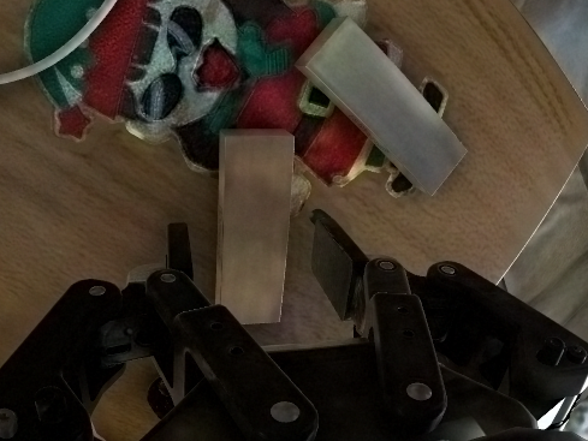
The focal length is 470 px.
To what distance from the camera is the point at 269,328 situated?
20.6 cm

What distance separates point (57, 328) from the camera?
0.300 ft

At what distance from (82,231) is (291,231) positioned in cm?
8.4

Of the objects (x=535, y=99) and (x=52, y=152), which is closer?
(x=52, y=152)

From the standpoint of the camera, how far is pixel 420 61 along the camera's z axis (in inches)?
7.15

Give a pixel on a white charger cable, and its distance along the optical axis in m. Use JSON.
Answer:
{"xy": [102, 13], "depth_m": 0.134}

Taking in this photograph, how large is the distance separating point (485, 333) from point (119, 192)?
0.439ft

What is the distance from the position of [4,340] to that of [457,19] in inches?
9.57

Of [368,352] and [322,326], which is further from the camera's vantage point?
[322,326]

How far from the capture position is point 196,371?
0.329 ft

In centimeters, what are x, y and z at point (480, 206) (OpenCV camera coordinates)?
(9.1, -0.5, 21.6)

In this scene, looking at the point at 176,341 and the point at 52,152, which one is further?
the point at 52,152

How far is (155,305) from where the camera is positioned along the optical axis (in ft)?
0.36

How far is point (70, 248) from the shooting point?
168mm

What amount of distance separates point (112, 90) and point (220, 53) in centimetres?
4.2

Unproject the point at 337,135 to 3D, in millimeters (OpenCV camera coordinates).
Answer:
(18, -33, 182)

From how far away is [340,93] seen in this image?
0.16m

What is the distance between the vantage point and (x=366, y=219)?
19.9 cm
